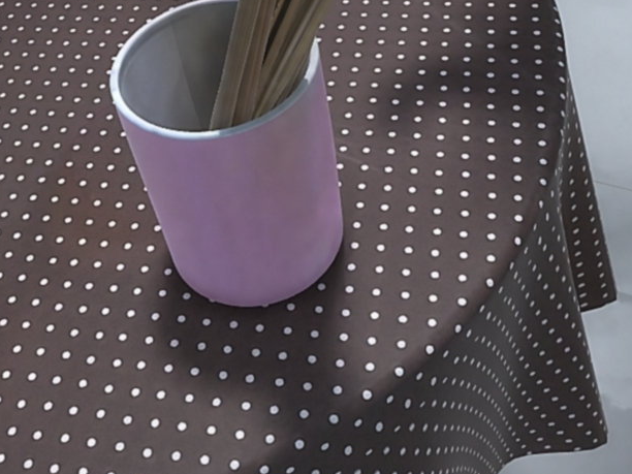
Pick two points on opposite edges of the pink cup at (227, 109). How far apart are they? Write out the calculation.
Physical span ≈ 13.6 cm
Opposite edges: (192, 2), (290, 297)
Span in pixels = √((290 - 192)² + (297 - 2)²) = 311 px
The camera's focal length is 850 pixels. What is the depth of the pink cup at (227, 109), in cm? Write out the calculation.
Depth = focal length × physical span / span in pixels = 850 × 13.6 / 311 = 37.2 cm
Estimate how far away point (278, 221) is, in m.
0.344
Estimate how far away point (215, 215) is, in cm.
33.6
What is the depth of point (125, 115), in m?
0.318
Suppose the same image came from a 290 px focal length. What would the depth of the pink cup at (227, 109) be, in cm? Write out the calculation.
Depth = focal length × physical span / span in pixels = 290 × 13.6 / 311 = 12.7 cm
